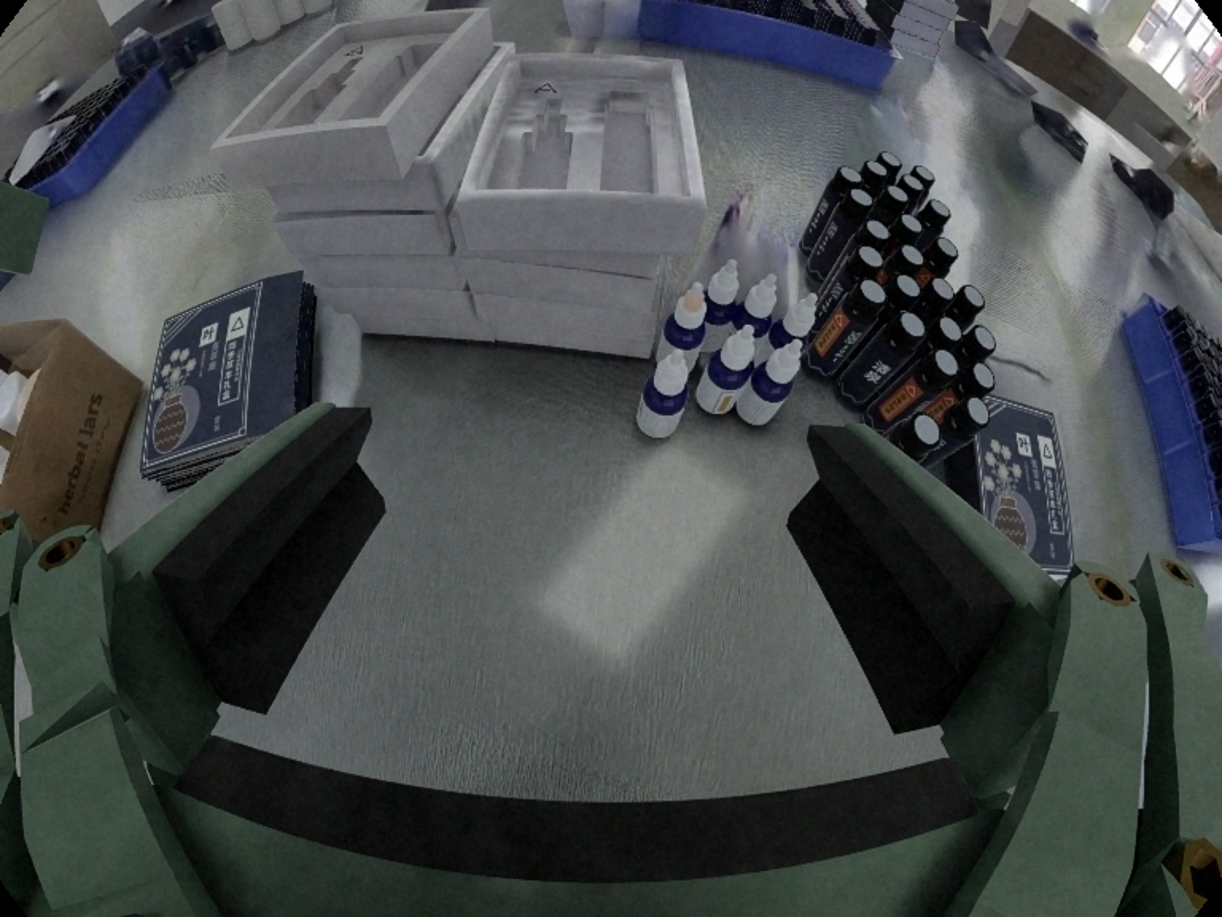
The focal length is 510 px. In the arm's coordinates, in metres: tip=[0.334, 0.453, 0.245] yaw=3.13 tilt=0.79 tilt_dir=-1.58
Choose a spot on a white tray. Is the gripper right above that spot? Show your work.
White tray: pixel (373, 77)
Where the gripper would land: (586, 585)
Error right in the picture ≈ -0.160 m
Error up in the picture ≈ 0.284 m
Picture right, in the arm's axes = (cos(yaw), sin(yaw)) = (cos(3.13), sin(3.13)) = (-1.000, 0.012)
Picture up, in the arm's axes = (-sin(yaw), cos(yaw)) = (-0.012, -1.000)
Move = error right × picture right + error up × picture up = -0.160 × (-1.000, 0.012) + 0.284 × (-0.012, -1.000) = (0.157, -0.286) m
Target = tip + move = (0.334, 0.453) + (0.157, -0.286) = (0.491, 0.167) m
Distance to move = √(0.157² + (-0.286)²) = 0.326 m
Lined up (within 0.02 m)? 0.326 ≥ 0.02, so no
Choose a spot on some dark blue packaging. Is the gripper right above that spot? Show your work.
Dark blue packaging: pixel (209, 381)
Where the gripper would land: (586, 585)
Error right in the picture ≈ -0.345 m
Error up in the picture ≈ 0.139 m
Picture right, in the arm's axes = (cos(yaw), sin(yaw)) = (cos(3.13), sin(3.13)) = (-1.000, 0.012)
Picture up, in the arm's axes = (-sin(yaw), cos(yaw)) = (-0.012, -1.000)
Move = error right × picture right + error up × picture up = -0.345 × (-1.000, 0.012) + 0.139 × (-0.012, -1.000) = (0.343, -0.143) m
Target = tip + move = (0.334, 0.453) + (0.343, -0.143) = (0.677, 0.310) m
Distance to move = √(0.343² + (-0.143)²) = 0.372 m
Lined up (within 0.02 m)? 0.372 ≥ 0.02, so no
